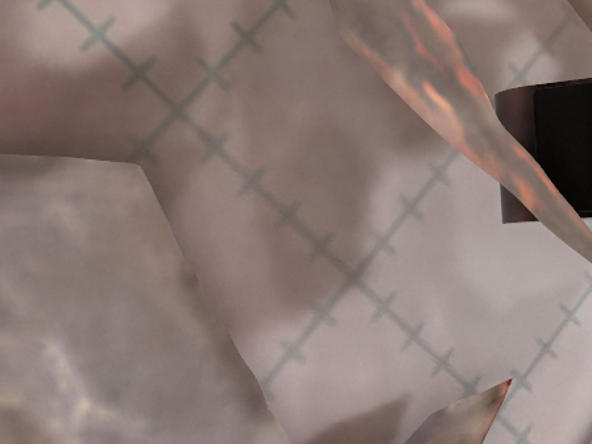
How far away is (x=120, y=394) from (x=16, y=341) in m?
0.017

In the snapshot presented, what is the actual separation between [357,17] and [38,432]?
0.265 feet

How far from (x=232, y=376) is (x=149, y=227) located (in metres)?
0.028

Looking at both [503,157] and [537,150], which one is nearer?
[503,157]

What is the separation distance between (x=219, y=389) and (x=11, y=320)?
3.4 cm

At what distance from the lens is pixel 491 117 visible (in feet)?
0.351

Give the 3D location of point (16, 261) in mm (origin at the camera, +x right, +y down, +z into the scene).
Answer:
(-40, 6, 116)

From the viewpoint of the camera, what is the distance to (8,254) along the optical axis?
116 mm

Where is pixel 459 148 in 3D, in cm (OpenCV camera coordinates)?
(2.2, -1.0, 10.4)

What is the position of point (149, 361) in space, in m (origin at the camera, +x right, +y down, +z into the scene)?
(-0.023, 0.022, 0.124)

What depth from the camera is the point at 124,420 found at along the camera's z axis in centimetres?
12.5

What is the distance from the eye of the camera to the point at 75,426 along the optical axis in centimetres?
12.5

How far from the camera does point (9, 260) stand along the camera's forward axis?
4.56 inches

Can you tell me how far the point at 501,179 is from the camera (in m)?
0.107

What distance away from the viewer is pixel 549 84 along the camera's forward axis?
129 mm

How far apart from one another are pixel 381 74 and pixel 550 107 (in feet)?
0.126

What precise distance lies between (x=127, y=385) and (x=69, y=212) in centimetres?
2.8

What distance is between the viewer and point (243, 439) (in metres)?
0.132

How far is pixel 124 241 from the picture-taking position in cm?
12.0
